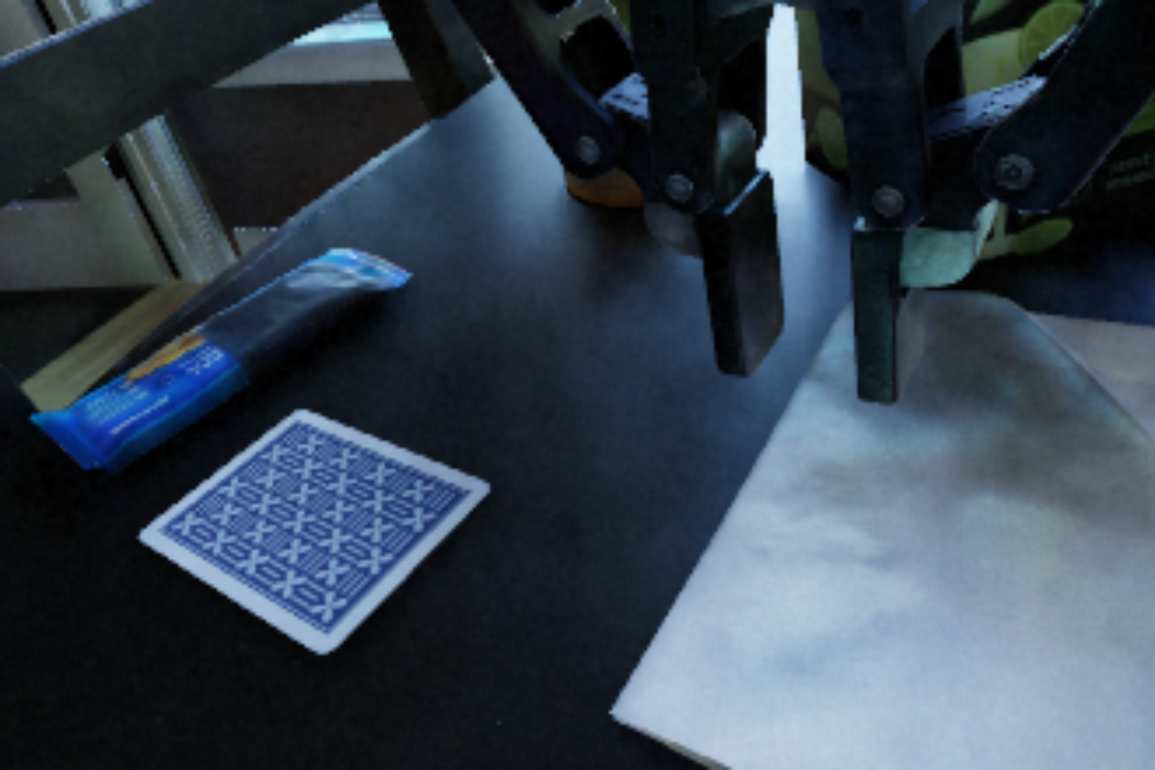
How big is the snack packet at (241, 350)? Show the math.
Actual size ≈ 13.2 cm
Edges: (63, 450), (392, 266)
Size in the image = √((392 − 63)² + (450 − 266)²) = 377 px
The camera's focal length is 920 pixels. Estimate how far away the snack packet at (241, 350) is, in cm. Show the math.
Depth = focal length × actual size / size in the image = 920 × 13.2 / 377 = 32.2 cm
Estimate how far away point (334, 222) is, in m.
0.433
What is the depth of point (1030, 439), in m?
0.225
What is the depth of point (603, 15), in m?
0.177
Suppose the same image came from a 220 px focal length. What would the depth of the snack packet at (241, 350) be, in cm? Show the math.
Depth = focal length × actual size / size in the image = 220 × 13.2 / 377 = 7.7 cm
